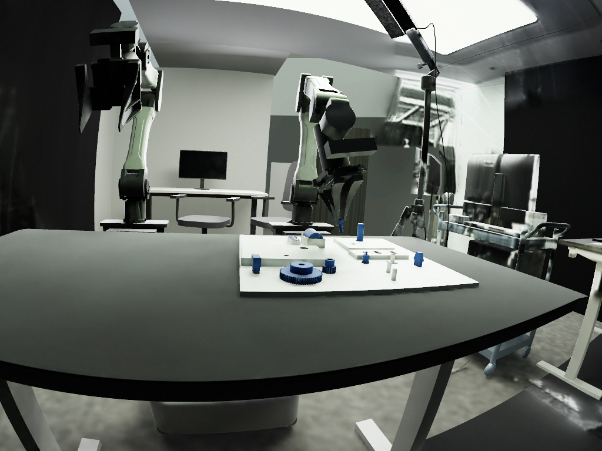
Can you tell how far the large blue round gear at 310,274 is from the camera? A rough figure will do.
It's about 42 centimetres away.
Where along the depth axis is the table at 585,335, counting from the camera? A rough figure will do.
100 centimetres, roughly.
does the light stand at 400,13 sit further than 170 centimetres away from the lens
No.
